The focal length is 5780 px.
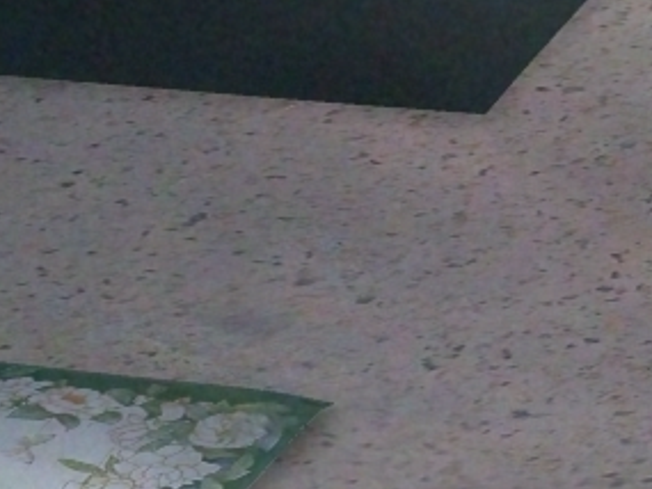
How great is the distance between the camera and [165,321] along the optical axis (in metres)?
1.23

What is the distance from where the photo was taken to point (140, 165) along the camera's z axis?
1310 millimetres

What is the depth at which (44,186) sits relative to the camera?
4.279ft

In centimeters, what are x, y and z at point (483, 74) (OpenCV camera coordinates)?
(3.6, -3.9, 133.6)

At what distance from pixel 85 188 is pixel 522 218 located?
104 mm

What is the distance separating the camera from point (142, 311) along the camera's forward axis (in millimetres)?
1239

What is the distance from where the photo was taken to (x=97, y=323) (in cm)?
123.6

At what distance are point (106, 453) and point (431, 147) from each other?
0.526 ft

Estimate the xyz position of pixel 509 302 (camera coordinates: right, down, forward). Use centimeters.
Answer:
(3.9, 1.2, 122.7)

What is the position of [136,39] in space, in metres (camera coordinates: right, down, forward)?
(-0.045, -0.049, 1.372)

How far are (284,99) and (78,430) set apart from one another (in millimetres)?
174

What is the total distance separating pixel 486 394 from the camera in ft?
3.90

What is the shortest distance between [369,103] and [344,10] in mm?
54

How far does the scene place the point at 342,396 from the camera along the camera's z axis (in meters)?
1.19

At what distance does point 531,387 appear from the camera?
1.19 m

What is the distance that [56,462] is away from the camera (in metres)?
1.17
